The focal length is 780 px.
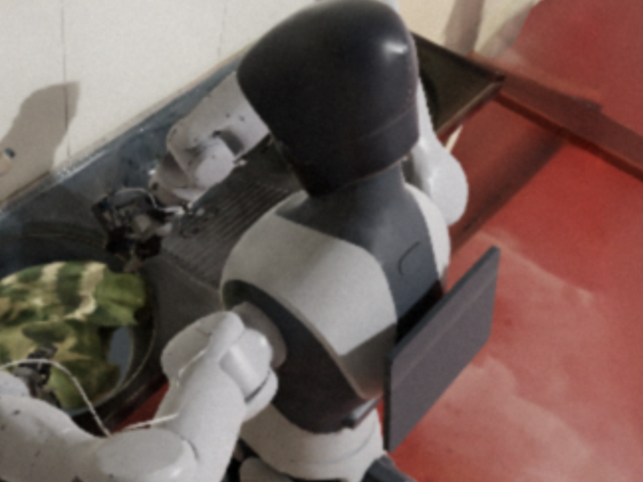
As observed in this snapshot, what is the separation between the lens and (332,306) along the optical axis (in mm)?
985

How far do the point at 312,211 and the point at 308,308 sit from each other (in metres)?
0.129

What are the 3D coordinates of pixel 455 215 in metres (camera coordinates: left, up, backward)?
(-0.200, 0.039, -1.274)

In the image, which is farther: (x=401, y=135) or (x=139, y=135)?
(x=139, y=135)

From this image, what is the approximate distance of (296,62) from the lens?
88.5 cm

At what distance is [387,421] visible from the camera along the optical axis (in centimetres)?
101.5

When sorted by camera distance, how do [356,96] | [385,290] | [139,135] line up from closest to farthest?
[356,96], [385,290], [139,135]

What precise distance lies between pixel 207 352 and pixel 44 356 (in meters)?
0.325

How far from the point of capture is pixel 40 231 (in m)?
1.509

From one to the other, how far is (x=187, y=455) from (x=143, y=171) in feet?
3.830

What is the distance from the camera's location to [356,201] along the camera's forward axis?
3.203 feet

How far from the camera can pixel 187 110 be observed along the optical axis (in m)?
1.804

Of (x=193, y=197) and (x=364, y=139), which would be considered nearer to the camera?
(x=364, y=139)

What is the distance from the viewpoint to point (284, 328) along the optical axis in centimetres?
100.1

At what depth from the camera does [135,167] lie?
1749 mm

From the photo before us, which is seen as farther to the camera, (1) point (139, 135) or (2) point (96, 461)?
(1) point (139, 135)

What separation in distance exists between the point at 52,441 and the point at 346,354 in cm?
39.7

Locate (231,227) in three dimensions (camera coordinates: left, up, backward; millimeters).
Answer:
(195, 30, -1689)

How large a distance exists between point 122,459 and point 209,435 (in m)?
0.112

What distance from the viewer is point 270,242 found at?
104.0cm

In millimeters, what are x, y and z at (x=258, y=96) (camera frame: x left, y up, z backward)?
(75, 173, -937)

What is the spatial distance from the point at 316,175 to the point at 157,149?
2.965 ft

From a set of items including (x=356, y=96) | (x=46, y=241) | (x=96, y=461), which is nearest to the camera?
(x=96, y=461)
